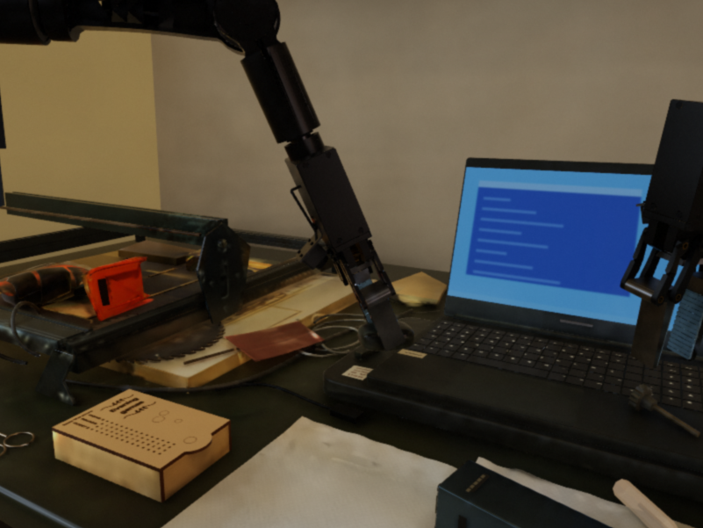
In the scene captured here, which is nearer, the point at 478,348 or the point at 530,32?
the point at 478,348

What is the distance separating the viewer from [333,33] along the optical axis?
118.5cm

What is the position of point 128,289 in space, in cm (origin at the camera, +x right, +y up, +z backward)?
(-34.1, -3.8, -85.5)

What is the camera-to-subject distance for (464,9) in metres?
1.04

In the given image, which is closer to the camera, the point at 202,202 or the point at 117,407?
the point at 117,407

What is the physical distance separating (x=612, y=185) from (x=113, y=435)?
63.5cm

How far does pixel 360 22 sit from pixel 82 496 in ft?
3.33

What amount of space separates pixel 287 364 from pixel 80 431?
0.848ft

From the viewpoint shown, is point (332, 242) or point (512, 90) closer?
point (332, 242)

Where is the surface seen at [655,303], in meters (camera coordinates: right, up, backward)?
(0.238, -0.031, -0.426)

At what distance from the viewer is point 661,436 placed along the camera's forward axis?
0.48 m

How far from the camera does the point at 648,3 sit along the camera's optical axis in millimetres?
896

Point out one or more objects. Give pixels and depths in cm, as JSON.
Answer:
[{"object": "black laser engraver machine", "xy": [66, 350], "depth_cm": 61.1}, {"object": "wooden box", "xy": [147, 440], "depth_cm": 48.0}, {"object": "orange rectangular block", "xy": [125, 282], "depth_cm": 84.6}]

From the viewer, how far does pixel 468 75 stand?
1065mm

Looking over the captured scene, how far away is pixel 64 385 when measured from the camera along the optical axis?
606 millimetres

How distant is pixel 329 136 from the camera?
124.3 centimetres

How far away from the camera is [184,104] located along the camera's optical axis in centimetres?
143.0

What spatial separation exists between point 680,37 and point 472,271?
552 millimetres
